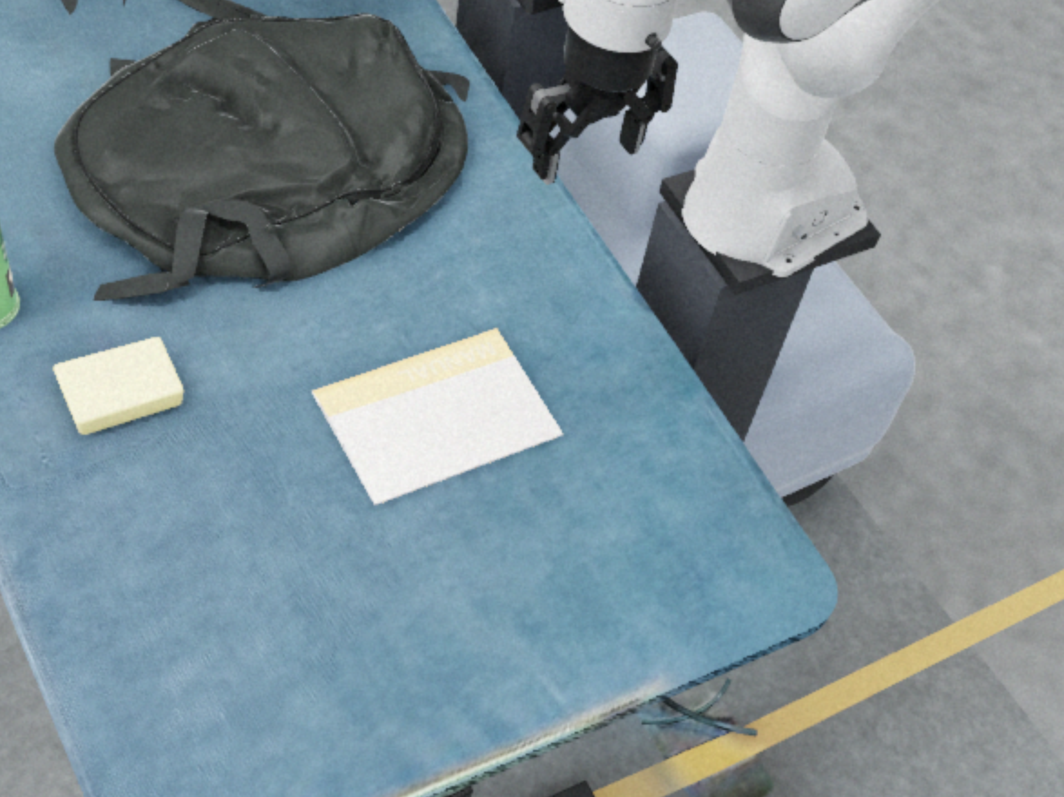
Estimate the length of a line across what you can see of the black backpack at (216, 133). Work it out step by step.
True size ≈ 43.8 cm
Endpoints: (54, 147), (460, 112)
Apparent size = √((460 − 54)² + (147 − 112)²) = 408 px
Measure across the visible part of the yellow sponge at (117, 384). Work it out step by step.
True size ≈ 10.2 cm
Endpoints: (67, 400), (173, 367)
Apparent size = √((173 − 67)² + (400 − 367)²) = 111 px
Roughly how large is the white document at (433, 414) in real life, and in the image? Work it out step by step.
True size ≈ 21.0 cm
Endpoints: (342, 448), (529, 379)
Apparent size = √((529 − 342)² + (448 − 379)²) = 199 px
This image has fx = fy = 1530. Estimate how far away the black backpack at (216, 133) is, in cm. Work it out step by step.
Distance = focal length × true size ÷ apparent size = 1530 × 43.8 ÷ 408 = 164.2 cm
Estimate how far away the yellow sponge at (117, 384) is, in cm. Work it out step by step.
Distance = focal length × true size ÷ apparent size = 1530 × 10.2 ÷ 111 = 140.6 cm
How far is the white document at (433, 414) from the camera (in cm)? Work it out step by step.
Distance = focal length × true size ÷ apparent size = 1530 × 21.0 ÷ 199 = 161.5 cm
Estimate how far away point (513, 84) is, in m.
2.05
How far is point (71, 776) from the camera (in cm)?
203.8
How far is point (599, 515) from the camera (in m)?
1.52
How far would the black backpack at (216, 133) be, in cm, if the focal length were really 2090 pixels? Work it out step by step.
Distance = focal length × true size ÷ apparent size = 2090 × 43.8 ÷ 408 = 224.4 cm
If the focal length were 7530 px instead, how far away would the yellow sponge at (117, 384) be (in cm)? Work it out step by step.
Distance = focal length × true size ÷ apparent size = 7530 × 10.2 ÷ 111 = 691.9 cm
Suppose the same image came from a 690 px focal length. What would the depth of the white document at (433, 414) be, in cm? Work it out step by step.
Distance = focal length × true size ÷ apparent size = 690 × 21.0 ÷ 199 = 72.8 cm
